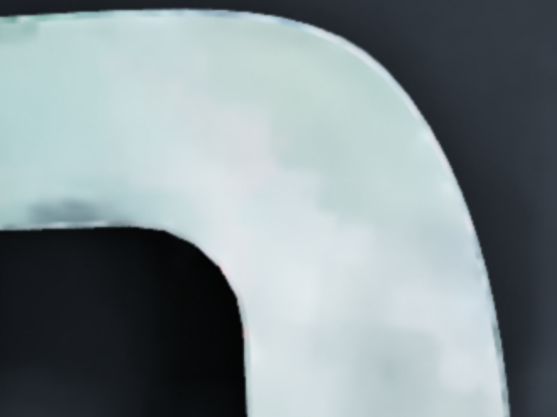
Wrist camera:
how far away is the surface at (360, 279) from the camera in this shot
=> 98 millimetres
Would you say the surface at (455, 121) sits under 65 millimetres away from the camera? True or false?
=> False
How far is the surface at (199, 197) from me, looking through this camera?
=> 98 millimetres
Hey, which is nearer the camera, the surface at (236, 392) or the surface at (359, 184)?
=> The surface at (359, 184)
